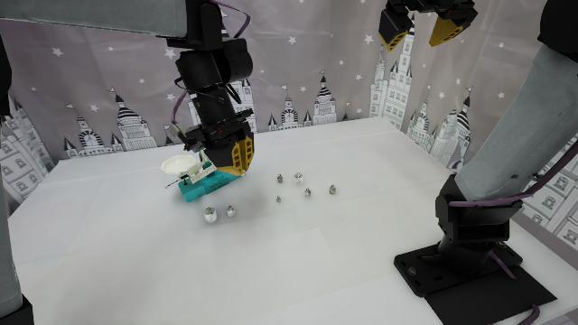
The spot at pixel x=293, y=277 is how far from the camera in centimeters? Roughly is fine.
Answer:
43 cm
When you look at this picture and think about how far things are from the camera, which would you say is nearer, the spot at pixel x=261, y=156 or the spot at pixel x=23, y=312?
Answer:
the spot at pixel x=23, y=312
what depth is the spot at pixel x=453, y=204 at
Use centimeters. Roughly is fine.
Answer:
37 cm
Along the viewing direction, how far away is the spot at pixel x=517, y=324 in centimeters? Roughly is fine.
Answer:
36 cm
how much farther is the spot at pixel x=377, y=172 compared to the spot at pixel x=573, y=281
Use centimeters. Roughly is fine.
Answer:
25 cm
